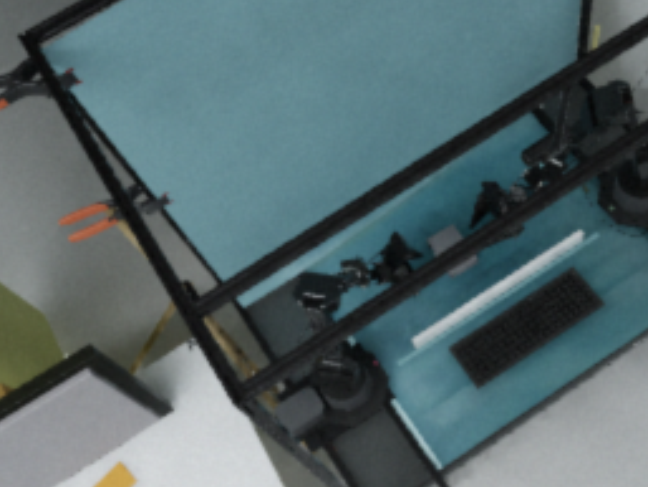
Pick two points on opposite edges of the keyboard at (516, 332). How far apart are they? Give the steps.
Real size ≈ 39.6 cm
Opposite edges: (463, 368), (588, 285)
Apparent size = √((588 − 463)² + (368 − 285)²) = 150 px
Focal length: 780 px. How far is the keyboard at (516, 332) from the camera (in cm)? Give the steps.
Distance from the camera = focal length × real size ÷ apparent size = 780 × 39.6 ÷ 150 = 205.9 cm
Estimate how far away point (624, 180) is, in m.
2.06
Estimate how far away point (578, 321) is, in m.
2.02
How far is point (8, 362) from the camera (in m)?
2.46
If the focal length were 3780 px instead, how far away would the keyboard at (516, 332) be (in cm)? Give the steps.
Distance from the camera = focal length × real size ÷ apparent size = 3780 × 39.6 ÷ 150 = 997.9 cm
